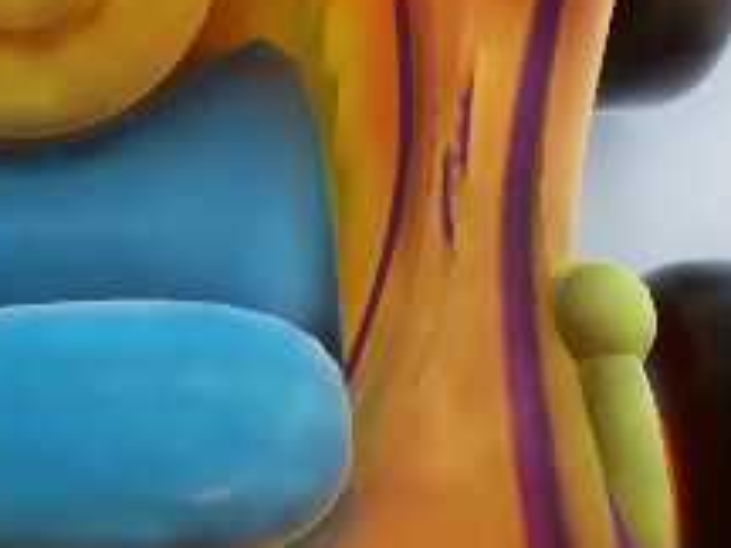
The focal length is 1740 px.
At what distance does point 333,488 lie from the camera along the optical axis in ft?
0.26

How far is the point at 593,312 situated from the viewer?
88 millimetres

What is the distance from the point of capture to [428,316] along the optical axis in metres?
0.09

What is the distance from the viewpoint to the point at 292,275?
9.1 cm

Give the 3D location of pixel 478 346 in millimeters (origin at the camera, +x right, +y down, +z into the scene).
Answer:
(5, 4, 86)

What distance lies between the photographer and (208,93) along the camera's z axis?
0.308 ft

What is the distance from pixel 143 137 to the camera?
9.3 centimetres

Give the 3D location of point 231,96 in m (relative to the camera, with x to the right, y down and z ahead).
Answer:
(-0.007, -0.010, 0.094)

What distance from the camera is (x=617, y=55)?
0.12 m

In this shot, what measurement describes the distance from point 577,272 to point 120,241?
2.4 cm

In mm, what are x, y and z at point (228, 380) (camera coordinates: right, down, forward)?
(-6, 5, 75)

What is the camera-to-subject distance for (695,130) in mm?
146

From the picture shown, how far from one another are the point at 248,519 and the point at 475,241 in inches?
0.79

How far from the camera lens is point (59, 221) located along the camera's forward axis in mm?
91
